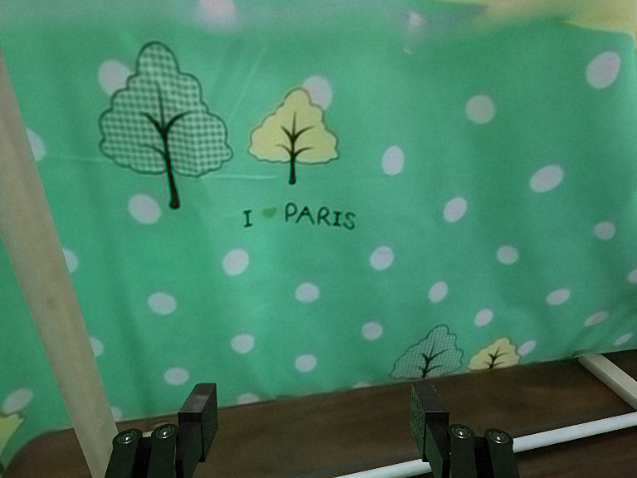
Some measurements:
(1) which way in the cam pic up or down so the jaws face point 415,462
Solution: down
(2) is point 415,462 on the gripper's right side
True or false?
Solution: True.
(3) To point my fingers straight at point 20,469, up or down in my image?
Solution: down
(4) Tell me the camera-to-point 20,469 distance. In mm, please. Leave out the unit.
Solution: 383
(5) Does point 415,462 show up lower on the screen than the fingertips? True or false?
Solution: True.
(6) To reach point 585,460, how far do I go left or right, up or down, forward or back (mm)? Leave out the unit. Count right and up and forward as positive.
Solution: [+296, -226, +240]
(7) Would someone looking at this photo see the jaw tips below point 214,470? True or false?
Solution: False.
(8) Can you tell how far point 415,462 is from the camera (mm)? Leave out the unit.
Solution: 373
